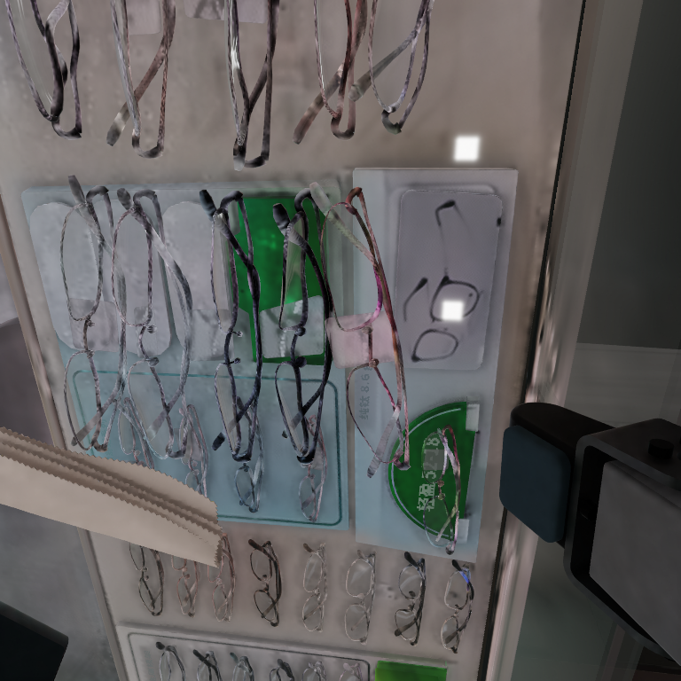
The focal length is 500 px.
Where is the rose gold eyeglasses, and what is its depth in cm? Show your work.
Pixel: (363, 277)
Endpoints: (327, 333), (394, 318)
Span in pixels = √((394 − 327)² + (333 − 318)²) = 69 px
Physical span ≈ 3.3 cm
Depth = focal length × physical span / span in pixels = 500 × 3.3 / 69 = 23.9 cm
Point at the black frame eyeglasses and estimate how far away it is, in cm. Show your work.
Pixel: (285, 335)
Endpoints: (296, 195), (296, 453)
Span in pixels = 453 − 195 = 258 px
Physical span ≈ 11.8 cm
Depth = focal length × physical span / span in pixels = 500 × 11.8 / 258 = 22.9 cm
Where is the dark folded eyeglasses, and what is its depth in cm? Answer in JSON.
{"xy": [231, 15], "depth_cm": 17.8}
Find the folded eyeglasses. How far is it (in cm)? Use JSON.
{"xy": [128, 301], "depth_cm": 21.7}
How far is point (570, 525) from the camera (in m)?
0.105
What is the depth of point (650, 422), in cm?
10.1
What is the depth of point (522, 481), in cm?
11.3
